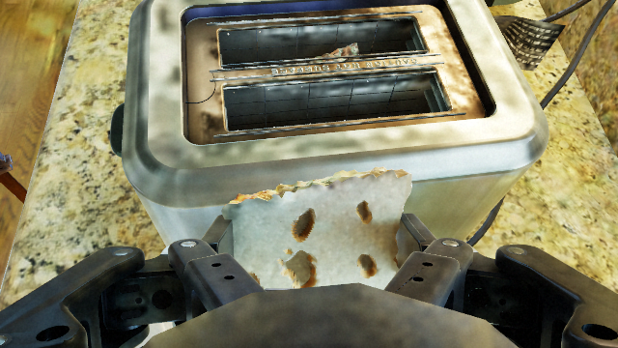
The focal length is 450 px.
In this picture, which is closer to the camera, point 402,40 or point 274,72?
point 274,72

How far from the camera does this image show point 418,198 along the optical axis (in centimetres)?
28.2

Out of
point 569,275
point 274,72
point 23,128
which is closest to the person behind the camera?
point 569,275

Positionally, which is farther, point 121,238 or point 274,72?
point 121,238

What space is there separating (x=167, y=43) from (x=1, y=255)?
4.473 feet

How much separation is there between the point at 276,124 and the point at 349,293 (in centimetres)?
29.7

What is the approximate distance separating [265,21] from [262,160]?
0.408 feet

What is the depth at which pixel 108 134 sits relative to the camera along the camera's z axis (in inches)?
19.15

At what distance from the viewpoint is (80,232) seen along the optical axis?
0.428m

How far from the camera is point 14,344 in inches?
3.26

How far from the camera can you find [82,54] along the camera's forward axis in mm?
543

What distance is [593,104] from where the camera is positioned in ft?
1.785

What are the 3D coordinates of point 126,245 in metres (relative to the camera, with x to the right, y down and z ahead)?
(-0.171, 0.067, 0.424)

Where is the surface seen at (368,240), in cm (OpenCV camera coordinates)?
(2.3, 2.5, 17.2)

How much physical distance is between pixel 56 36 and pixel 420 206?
194.0cm

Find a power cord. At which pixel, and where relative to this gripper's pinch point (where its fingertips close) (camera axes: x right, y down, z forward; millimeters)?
(547, 99), offset (221, -95, 236)

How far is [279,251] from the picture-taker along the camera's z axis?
0.173m

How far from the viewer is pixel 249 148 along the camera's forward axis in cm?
25.3
